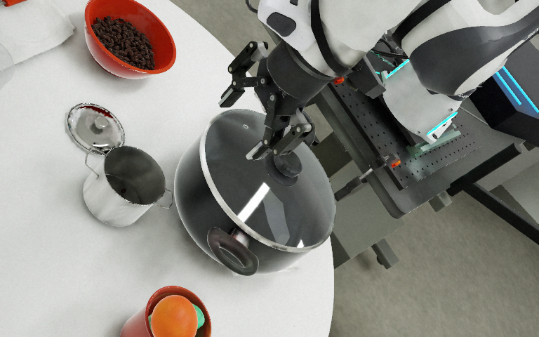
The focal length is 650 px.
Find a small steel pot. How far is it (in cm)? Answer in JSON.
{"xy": [143, 170], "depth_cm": 92.5}
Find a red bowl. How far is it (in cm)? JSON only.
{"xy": [136, 17], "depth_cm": 110.3}
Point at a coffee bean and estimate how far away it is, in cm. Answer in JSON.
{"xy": [126, 48], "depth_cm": 105.9}
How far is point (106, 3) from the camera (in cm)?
106.3
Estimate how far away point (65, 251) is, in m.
0.82
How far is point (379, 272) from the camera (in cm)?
247.4
